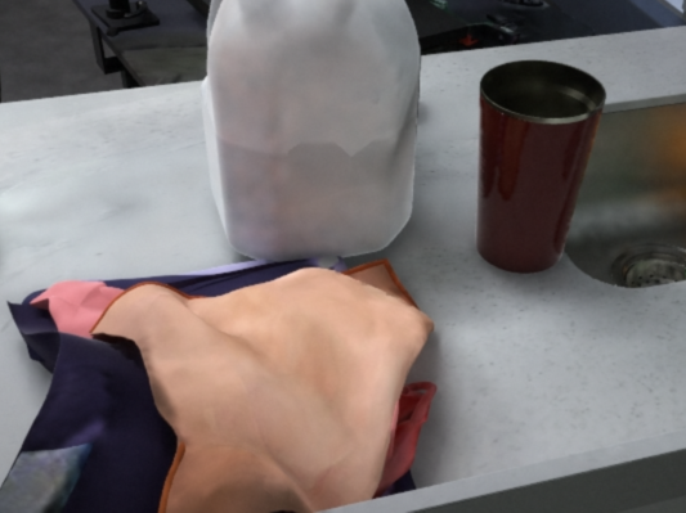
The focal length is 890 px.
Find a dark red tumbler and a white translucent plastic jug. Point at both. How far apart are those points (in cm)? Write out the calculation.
Dark red tumbler: pixel (529, 197), depth ≈ 63.3 cm
White translucent plastic jug: pixel (269, 112), depth ≈ 59.0 cm
Offset in the image plane ≈ 18.8 cm
Depth offset = 63.3 - 59.0 = 4.3 cm
Distance = √(offset in the image plane² + depth offset²) = √(18.8² + 4.3²) = 19.3 cm
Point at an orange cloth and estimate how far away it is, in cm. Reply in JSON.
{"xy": [306, 409], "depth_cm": 48.6}
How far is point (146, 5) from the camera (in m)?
1.227
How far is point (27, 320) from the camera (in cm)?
59.8
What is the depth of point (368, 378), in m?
0.504
